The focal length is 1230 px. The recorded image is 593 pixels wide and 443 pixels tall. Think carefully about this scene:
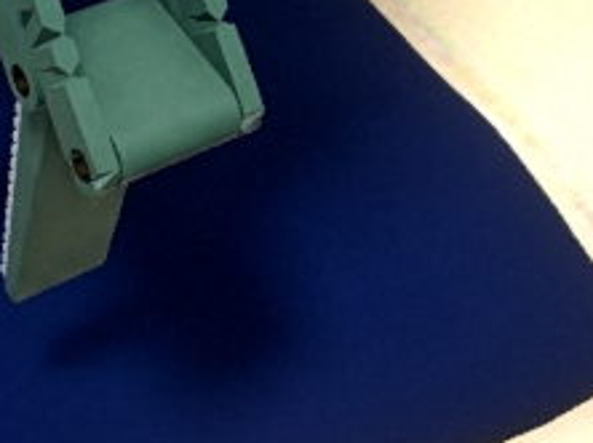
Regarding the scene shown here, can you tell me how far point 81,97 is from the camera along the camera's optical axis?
190 mm

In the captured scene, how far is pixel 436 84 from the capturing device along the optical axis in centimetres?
36.2

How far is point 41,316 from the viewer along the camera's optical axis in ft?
1.027

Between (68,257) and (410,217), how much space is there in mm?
106

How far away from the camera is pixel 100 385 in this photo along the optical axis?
0.304m

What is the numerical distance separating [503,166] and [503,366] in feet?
0.196

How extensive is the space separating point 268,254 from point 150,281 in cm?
3.2

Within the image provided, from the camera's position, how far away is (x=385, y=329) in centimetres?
31.6

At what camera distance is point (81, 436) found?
0.976 feet

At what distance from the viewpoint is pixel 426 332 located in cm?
31.7

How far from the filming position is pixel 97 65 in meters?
0.201

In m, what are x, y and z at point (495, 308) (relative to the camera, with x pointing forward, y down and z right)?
(0.321, 0.022, 0.050)

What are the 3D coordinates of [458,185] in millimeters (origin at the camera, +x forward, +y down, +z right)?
(338, -10, 44)

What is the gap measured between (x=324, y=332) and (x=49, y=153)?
0.115 meters

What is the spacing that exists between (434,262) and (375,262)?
0.050ft

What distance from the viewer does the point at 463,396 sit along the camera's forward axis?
1.031 feet

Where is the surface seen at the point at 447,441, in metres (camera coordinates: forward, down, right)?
(0.316, 0.055, 0.037)
